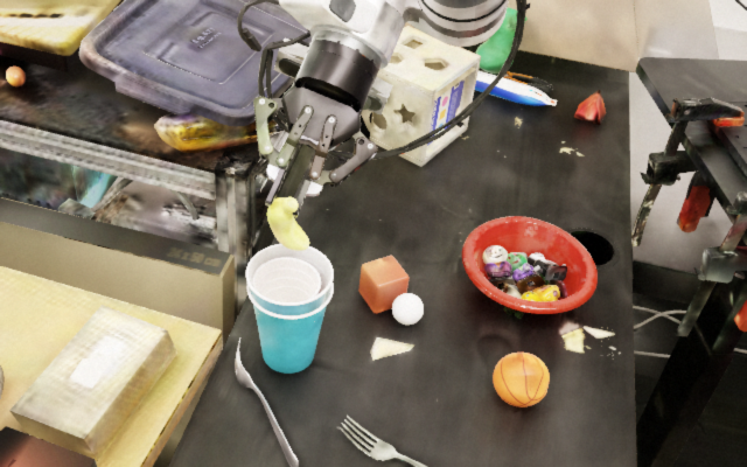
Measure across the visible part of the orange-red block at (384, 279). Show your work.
True span ≈ 6.4 cm
Opposite edges: (362, 296), (402, 268)
Apparent span = √((402 − 362)² + (296 − 268)²) = 49 px
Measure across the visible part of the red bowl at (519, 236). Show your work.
True span ≈ 17.7 cm
Opposite edges: (465, 239), (593, 291)
Apparent span = √((593 − 465)² + (291 − 239)²) = 138 px
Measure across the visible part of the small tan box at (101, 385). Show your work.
True span ≈ 10.1 cm
Opposite edges: (58, 353), (135, 410)
Apparent span = √((135 − 58)² + (410 − 353)²) = 96 px
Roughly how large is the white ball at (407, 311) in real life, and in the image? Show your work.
True span ≈ 3.8 cm
Opposite edges: (407, 293), (407, 324)
Apparent span = 324 − 293 = 31 px
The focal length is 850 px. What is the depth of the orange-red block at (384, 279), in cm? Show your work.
Distance from the camera = focal length × true span ÷ apparent span = 850 × 6.4 ÷ 49 = 111.0 cm
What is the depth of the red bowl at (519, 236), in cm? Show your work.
Distance from the camera = focal length × true span ÷ apparent span = 850 × 17.7 ÷ 138 = 109.0 cm
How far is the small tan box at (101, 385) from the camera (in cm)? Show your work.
Distance from the camera = focal length × true span ÷ apparent span = 850 × 10.1 ÷ 96 = 89.4 cm
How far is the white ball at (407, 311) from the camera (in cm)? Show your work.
Distance from the camera = focal length × true span ÷ apparent span = 850 × 3.8 ÷ 31 = 104.2 cm
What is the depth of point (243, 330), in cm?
103.9
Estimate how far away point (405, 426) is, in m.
0.95
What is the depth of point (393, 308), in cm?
105.4
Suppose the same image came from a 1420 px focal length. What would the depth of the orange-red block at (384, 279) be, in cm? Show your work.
Distance from the camera = focal length × true span ÷ apparent span = 1420 × 6.4 ÷ 49 = 185.5 cm
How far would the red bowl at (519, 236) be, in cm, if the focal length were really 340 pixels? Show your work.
Distance from the camera = focal length × true span ÷ apparent span = 340 × 17.7 ÷ 138 = 43.6 cm
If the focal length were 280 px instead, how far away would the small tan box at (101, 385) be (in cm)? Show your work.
Distance from the camera = focal length × true span ÷ apparent span = 280 × 10.1 ÷ 96 = 29.5 cm
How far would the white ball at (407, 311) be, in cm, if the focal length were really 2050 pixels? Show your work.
Distance from the camera = focal length × true span ÷ apparent span = 2050 × 3.8 ÷ 31 = 251.3 cm
